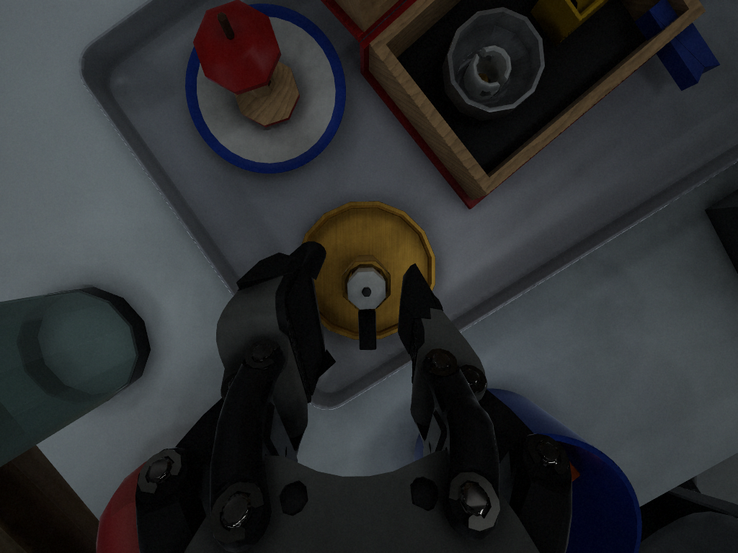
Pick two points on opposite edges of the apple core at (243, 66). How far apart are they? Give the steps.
Actual size ≈ 3.6 cm
Edges: (211, 80), (280, 51)
Size in the image = sqrt((280 - 211)^2 + (80 - 51)^2) = 75 px
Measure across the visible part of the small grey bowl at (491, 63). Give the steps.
Actual size ≈ 5.4 cm
Edges: (449, 46), (538, 82)
Size in the image = sqrt((538 - 449)^2 + (82 - 46)^2) = 96 px
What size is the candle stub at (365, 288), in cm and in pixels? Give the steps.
Actual size ≈ 1.6 cm
Edges: (347, 288), (385, 288)
Size in the image = 385 - 347 = 38 px
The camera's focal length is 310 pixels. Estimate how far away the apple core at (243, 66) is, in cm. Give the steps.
Depth = focal length * actual size / size in the image = 310 * 3.6 / 75 = 14.9 cm
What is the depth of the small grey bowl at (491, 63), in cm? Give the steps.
Depth = focal length * actual size / size in the image = 310 * 5.4 / 96 = 17.4 cm
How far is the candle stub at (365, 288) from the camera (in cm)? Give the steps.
Depth = focal length * actual size / size in the image = 310 * 1.6 / 38 = 13.1 cm
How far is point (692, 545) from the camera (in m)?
0.260
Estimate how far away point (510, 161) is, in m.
0.179
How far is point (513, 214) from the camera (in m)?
0.213
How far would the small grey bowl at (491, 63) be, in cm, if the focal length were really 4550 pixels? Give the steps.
Depth = focal length * actual size / size in the image = 4550 * 5.4 / 96 = 255.9 cm
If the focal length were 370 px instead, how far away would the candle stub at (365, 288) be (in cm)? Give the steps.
Depth = focal length * actual size / size in the image = 370 * 1.6 / 38 = 15.6 cm
